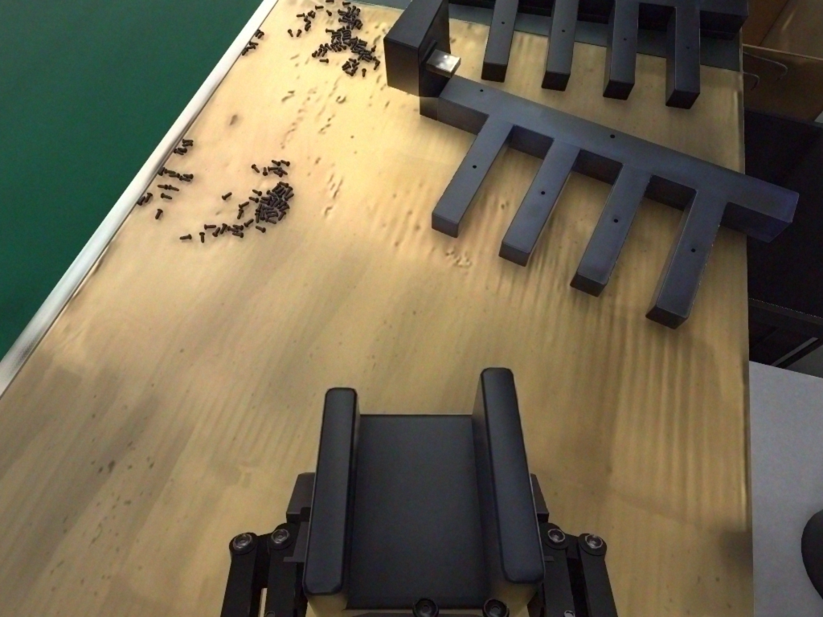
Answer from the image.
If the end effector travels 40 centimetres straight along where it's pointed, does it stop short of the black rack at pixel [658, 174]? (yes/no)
No
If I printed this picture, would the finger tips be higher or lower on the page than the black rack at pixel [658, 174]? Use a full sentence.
The finger tips are lower in the picture.
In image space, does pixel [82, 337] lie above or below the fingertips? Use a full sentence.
In the shot, pixel [82, 337] is above the fingertips.
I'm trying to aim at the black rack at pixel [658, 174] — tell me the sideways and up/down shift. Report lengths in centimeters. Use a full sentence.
The sideways and vertical offset from the gripper's axis to the black rack at pixel [658, 174] is 13.4 centimetres to the right and 7.6 centimetres up.
